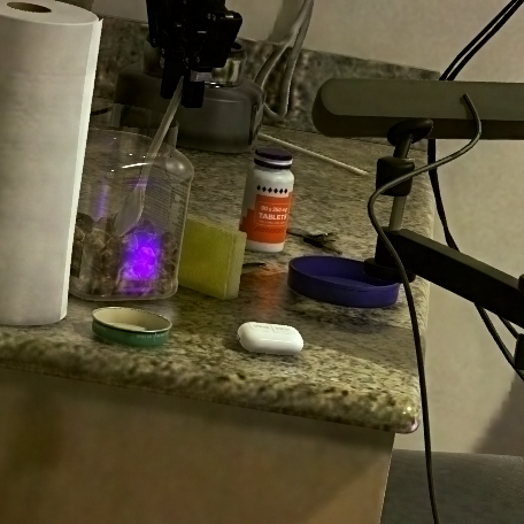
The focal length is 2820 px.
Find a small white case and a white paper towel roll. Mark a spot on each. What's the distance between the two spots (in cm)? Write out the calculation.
Small white case: pixel (253, 332), depth ~ 261.1 cm
White paper towel roll: pixel (40, 107), depth ~ 251.4 cm
Offset across the image ~ 27.0 cm
Depth offset = 261.1 - 251.4 = 9.7 cm
Straight-line distance = sqrt(offset across the image**2 + depth offset**2) = sqrt(27.0**2 + 9.7**2) = 28.7 cm
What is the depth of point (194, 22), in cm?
268.7
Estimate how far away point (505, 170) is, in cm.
369.9
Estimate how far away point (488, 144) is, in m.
3.689
